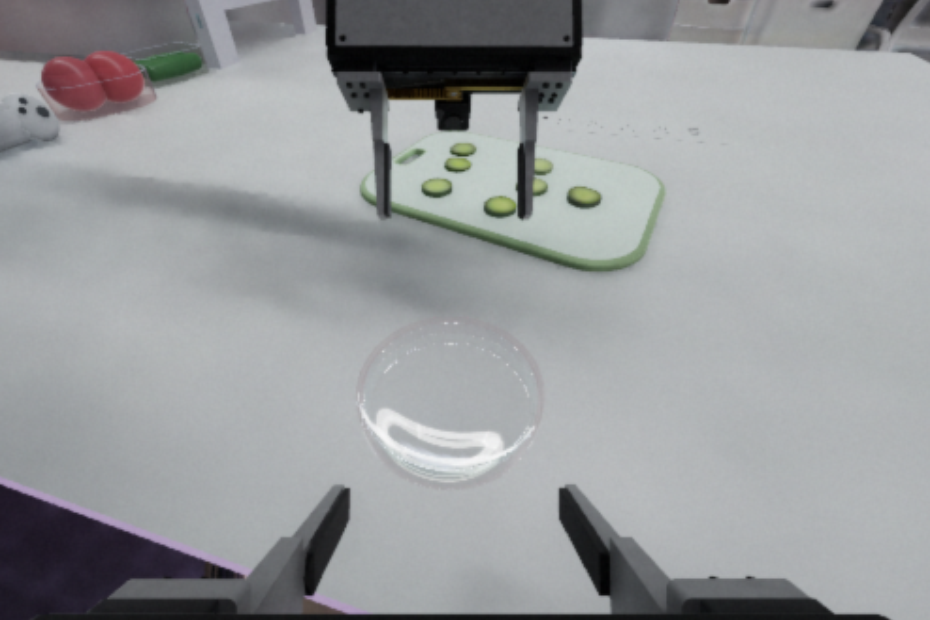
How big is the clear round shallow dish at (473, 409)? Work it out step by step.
Actual size ≈ 10.1 cm
Edge pixels: (355, 403), (543, 403)
Apparent size = 543 - 355 = 188 px
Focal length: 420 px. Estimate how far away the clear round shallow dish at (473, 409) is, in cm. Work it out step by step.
Distance = focal length · actual size / apparent size = 420 · 10.1 / 188 = 22.6 cm
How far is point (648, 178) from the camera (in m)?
0.44
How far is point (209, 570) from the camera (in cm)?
50.8
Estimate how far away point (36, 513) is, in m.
0.54
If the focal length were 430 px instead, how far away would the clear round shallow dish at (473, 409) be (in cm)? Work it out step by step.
Distance = focal length · actual size / apparent size = 430 · 10.1 / 188 = 23.1 cm
